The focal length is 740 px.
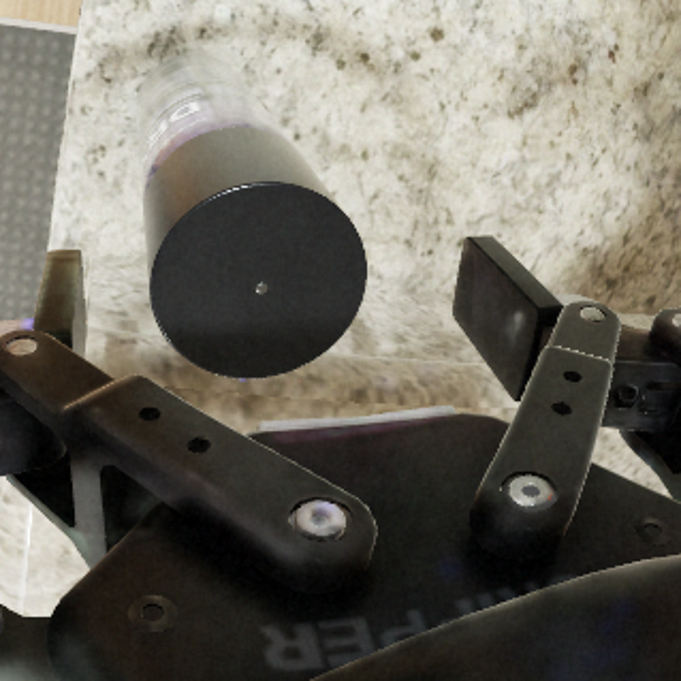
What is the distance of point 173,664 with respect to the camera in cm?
6.8

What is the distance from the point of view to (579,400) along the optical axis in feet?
0.336

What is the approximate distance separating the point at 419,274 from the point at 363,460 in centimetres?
29.7

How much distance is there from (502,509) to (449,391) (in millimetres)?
208

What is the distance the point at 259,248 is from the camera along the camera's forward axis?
16.2cm

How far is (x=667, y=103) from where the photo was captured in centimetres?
38.2

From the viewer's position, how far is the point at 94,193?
0.317 metres

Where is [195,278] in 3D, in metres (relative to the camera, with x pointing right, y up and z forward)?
(-0.032, 0.014, 0.162)

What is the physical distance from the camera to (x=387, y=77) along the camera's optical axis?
0.328 meters

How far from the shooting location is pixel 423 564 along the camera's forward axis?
0.273 ft

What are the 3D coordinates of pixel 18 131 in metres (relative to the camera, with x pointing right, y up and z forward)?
(-0.517, 0.331, 1.067)

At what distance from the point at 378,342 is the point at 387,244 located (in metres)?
0.063

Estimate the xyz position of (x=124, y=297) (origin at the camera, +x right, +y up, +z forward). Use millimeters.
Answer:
(-93, 17, 307)

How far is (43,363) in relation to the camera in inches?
4.05

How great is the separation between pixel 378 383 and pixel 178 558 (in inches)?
8.00

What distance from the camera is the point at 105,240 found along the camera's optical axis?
331 mm

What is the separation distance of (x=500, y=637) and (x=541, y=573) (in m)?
0.040

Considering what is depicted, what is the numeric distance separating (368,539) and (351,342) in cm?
25.1
